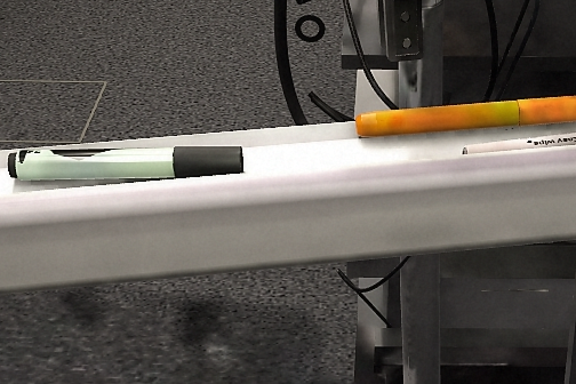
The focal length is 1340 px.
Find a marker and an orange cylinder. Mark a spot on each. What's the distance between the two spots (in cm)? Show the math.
Marker: at (24, 165), depth ~ 76.8 cm
Orange cylinder: at (497, 111), depth ~ 82.0 cm
Offset across the image ~ 27.7 cm
Depth offset = 82.0 - 76.8 = 5.2 cm
Distance = sqrt(offset across the image**2 + depth offset**2) = sqrt(27.7**2 + 5.2**2) = 28.2 cm
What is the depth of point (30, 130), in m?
2.327
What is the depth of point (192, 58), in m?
2.549
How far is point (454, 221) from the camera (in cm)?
76.1
